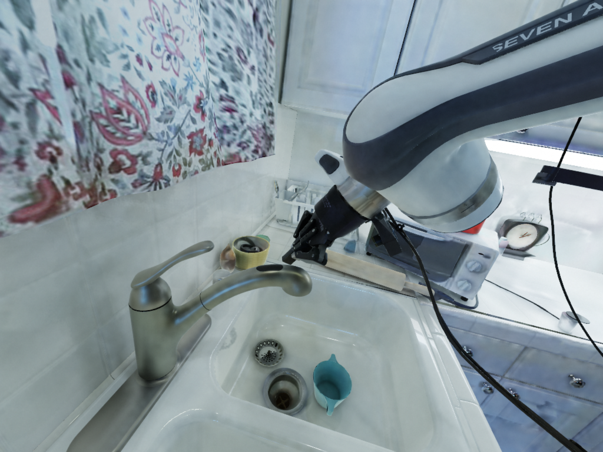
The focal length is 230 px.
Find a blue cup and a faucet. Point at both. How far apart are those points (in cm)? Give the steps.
Blue cup: pixel (340, 381), depth ≈ 59.7 cm
Faucet: pixel (165, 335), depth ≈ 33.2 cm
Difference across the image ≈ 38.9 cm
Depth difference = 59.7 − 33.2 = 26.5 cm
Straight-line distance = √(difference across the image² + depth difference²) = √(38.9² + 26.5²) = 47.1 cm
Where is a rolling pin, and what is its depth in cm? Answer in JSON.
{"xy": [393, 283], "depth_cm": 68.6}
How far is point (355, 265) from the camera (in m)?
0.72
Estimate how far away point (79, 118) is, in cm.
20.1
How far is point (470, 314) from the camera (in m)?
0.65
